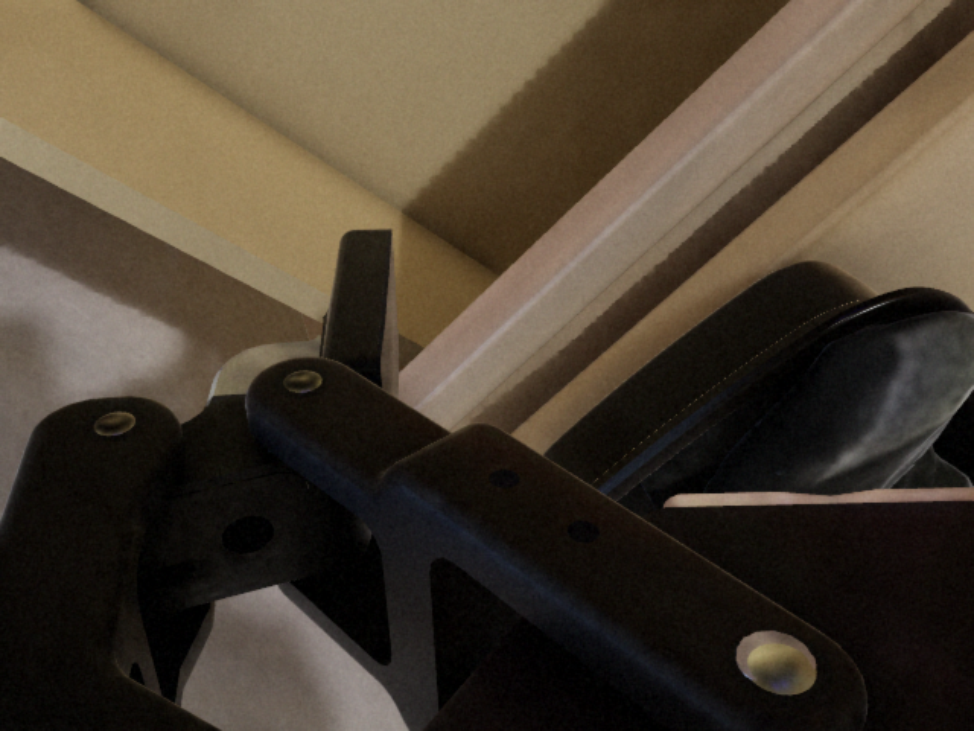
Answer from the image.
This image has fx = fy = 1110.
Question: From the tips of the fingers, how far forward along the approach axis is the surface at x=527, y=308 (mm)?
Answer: That'd be 149 mm.

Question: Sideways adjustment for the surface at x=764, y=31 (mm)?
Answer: Estimate: 56 mm to the right.

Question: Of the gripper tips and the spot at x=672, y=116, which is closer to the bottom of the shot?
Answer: The gripper tips are closer to the bottom edge than the spot at x=672, y=116.

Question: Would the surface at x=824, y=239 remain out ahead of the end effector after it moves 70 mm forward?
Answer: yes

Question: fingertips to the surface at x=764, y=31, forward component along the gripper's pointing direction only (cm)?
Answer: About 16.8 cm, forward only.

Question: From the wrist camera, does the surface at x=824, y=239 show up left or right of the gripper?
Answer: I'm going with right.

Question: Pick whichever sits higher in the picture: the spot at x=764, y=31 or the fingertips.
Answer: In the picture, the spot at x=764, y=31 appears higher than the fingertips.

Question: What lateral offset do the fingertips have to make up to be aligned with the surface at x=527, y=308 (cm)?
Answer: Estimate: 1.2 cm to the left.

